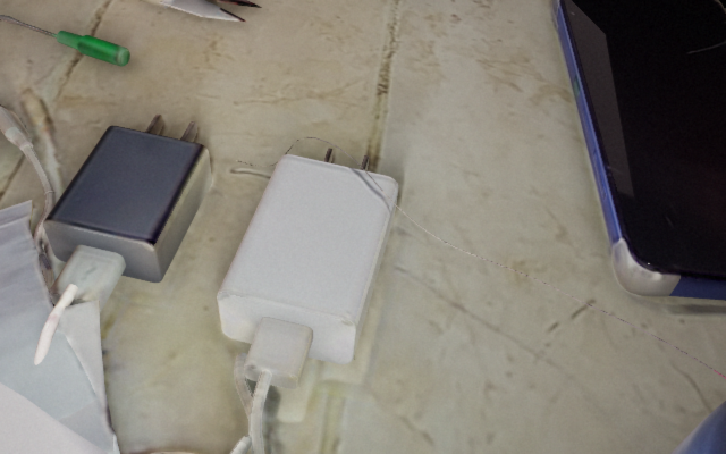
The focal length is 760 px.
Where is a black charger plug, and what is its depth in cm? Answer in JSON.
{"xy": [108, 204], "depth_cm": 22.8}
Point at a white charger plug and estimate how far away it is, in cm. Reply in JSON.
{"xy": [287, 283], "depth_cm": 20.9}
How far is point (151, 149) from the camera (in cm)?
24.4
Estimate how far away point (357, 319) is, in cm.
20.5
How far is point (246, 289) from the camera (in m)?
0.206
